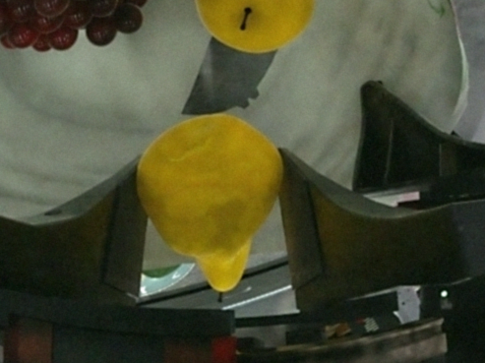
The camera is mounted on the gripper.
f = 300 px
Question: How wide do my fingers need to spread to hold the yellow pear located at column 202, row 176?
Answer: The width of the yellow pear located at column 202, row 176 is 0.061 m.

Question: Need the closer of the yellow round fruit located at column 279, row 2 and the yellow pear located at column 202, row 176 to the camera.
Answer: In the depth comparison of the yellow round fruit located at column 279, row 2 and the yellow pear located at column 202, row 176, the closer one is the yellow pear.

